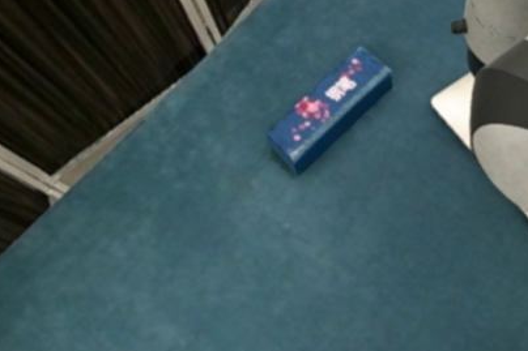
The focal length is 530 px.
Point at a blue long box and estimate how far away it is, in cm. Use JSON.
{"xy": [324, 124], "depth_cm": 60.8}
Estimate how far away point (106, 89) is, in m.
1.284
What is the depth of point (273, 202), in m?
0.621
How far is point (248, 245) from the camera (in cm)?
60.6
